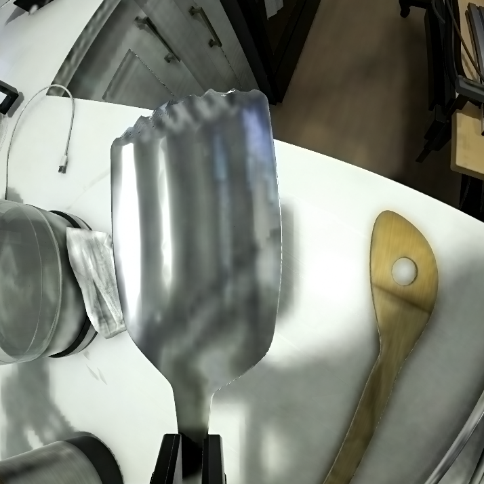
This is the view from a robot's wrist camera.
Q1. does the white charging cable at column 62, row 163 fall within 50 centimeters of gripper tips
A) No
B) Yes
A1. B

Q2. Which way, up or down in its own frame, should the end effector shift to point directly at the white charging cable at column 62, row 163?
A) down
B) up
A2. B

